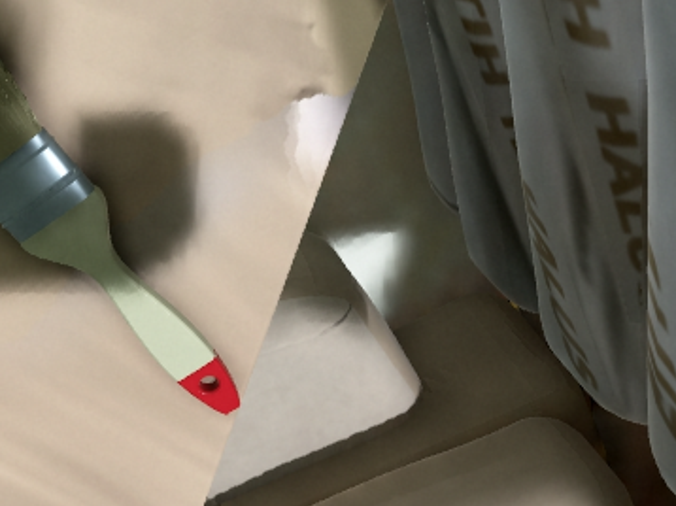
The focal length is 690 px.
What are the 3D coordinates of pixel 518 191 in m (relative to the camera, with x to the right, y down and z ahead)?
(0.101, -0.035, 0.409)

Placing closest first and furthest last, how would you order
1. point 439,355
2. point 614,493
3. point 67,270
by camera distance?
1. point 67,270
2. point 614,493
3. point 439,355

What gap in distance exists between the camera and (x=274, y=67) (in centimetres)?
26.1

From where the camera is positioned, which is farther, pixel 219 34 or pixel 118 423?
pixel 118 423

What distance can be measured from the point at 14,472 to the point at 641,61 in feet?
1.04

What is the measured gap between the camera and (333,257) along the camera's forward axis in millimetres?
558

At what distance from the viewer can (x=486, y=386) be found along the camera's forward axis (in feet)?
1.85

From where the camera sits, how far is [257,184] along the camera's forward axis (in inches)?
10.98

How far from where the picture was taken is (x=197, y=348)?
0.971 feet

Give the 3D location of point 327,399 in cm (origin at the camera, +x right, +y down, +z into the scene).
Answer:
(-0.9, 11.3, 53.3)

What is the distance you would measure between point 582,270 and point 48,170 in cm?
23.8

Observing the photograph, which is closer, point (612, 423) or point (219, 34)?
point (219, 34)

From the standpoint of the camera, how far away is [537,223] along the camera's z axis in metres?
0.36

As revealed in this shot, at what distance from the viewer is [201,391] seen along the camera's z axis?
30.7 cm

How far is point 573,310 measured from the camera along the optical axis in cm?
35.5

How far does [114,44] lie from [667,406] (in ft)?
0.82

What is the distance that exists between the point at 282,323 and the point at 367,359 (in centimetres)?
7.6
